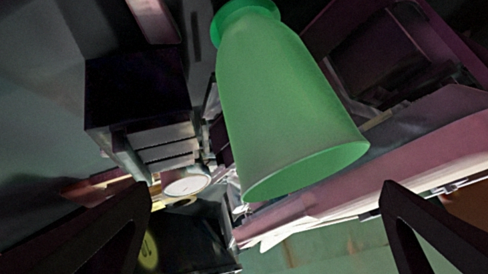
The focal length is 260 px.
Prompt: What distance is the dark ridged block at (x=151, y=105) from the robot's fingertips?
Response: about 10.5 centimeters

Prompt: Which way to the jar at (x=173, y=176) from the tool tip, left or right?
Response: left

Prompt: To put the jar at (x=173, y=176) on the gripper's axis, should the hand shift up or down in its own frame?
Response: down

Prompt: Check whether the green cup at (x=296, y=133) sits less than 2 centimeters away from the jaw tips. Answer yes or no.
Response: no

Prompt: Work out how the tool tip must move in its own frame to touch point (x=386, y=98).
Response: 10.3 centimeters to the right, 1.5 centimeters down, 12.1 centimeters forward

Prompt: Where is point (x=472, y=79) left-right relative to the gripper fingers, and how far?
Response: 17.4 centimeters to the right

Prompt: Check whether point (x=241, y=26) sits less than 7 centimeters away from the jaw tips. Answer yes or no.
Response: no

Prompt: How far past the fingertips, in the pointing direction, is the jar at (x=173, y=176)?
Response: about 13.3 centimeters

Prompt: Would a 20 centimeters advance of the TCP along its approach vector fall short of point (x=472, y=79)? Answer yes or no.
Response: no

